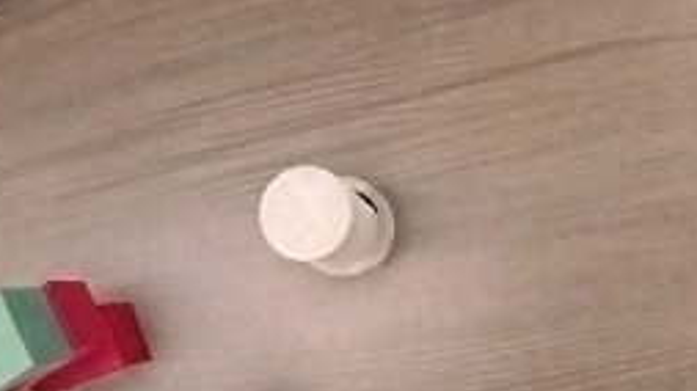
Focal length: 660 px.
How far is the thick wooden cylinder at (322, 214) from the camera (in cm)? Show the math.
Actual span ≈ 2.8 cm
Edge pixels: (286, 257), (347, 186)
Span in pixels = √((347 − 286)² + (257 − 186)²) = 94 px
Distance from the camera = focal length × actual span / span in pixels = 660 × 2.8 / 94 = 19.7 cm
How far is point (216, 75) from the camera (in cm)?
30.0
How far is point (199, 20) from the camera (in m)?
0.304
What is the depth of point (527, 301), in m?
0.284
